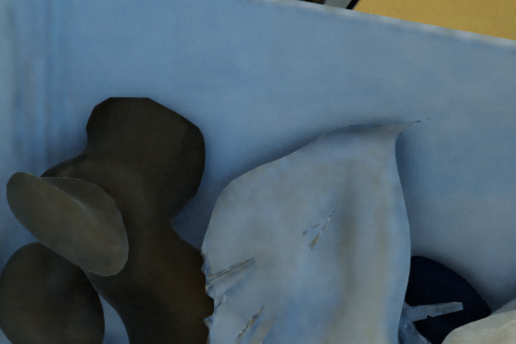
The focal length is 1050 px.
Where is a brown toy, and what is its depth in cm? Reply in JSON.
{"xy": [140, 191], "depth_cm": 38.5}
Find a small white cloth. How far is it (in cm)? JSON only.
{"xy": [270, 227], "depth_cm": 36.6}
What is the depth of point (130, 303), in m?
0.378
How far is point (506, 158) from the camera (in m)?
0.373
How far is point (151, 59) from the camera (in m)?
0.396
